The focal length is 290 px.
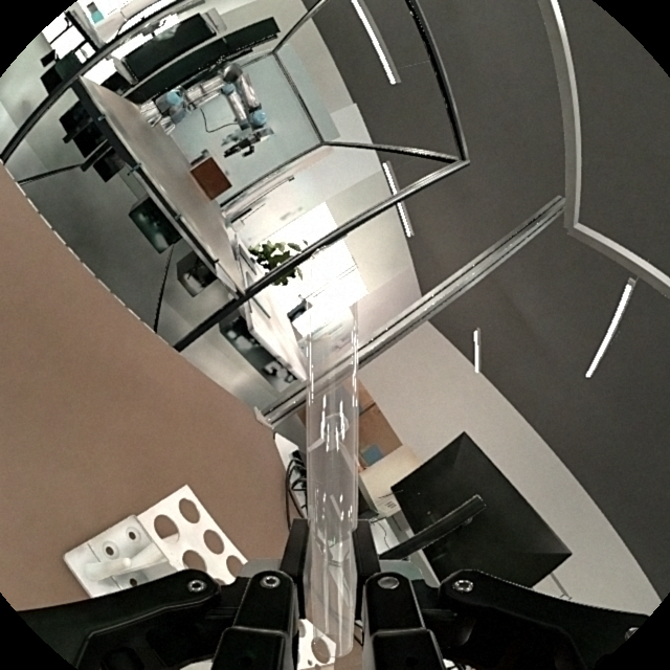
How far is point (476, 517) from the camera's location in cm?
58.1

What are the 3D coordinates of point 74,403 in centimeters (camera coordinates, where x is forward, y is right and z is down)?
(21.6, -27.7, 7.3)

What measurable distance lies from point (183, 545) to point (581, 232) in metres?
1.160

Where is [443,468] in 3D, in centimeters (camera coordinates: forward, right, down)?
(76.1, 32.1, 39.6)

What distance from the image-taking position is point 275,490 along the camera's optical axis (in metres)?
0.517

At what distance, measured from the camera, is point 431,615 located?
0.043m

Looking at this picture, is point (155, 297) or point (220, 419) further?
point (155, 297)

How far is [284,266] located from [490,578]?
3.882 ft

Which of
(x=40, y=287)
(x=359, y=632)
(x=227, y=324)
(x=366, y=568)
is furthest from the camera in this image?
(x=227, y=324)

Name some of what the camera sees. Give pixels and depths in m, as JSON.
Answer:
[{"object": "clear test tube", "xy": [336, 341], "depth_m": 0.092}, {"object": "white test tube rack", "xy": [163, 558], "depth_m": 0.133}]

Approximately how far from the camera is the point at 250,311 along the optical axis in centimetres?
127.7

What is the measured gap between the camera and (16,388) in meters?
0.147

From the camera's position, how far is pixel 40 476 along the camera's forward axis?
5.15 inches

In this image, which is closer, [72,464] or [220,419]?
[72,464]

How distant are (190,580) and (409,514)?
33.21 inches

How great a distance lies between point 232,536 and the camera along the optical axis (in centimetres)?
31.5

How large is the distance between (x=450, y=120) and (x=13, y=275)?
154.7cm

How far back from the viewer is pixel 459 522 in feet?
1.798
